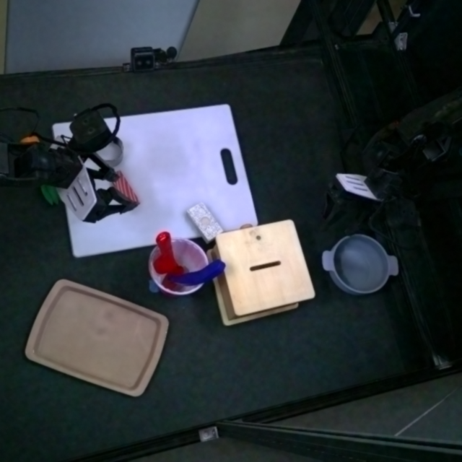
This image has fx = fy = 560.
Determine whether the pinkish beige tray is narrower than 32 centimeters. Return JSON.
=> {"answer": true}
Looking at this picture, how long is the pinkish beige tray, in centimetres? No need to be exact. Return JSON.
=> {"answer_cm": 23}
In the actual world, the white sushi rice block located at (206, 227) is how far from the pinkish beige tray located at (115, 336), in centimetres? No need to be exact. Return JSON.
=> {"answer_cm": 26}
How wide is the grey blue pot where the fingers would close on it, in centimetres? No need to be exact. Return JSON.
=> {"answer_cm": 12}
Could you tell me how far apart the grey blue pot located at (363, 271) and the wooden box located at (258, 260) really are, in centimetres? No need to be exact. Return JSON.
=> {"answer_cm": 27}
